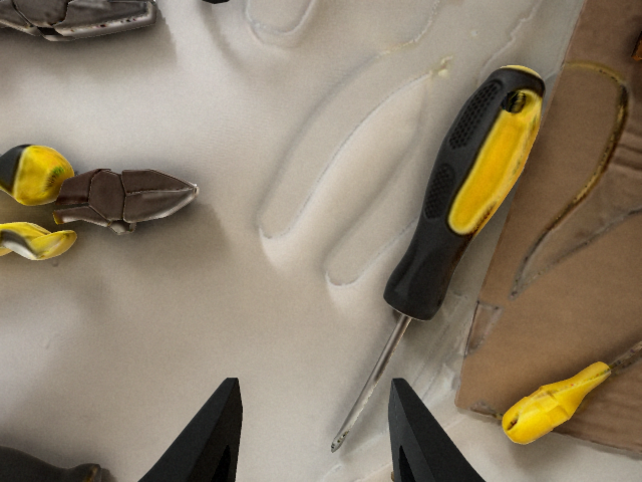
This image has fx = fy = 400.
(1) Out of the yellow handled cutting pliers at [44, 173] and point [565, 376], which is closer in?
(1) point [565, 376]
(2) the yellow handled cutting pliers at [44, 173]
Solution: 2
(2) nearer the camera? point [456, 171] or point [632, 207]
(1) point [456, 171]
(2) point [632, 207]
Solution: 1
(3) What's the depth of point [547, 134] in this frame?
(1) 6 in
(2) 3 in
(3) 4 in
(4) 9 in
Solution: 1
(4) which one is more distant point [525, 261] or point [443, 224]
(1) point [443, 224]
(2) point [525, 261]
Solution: 2
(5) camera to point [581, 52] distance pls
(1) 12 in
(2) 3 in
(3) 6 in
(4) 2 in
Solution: 3
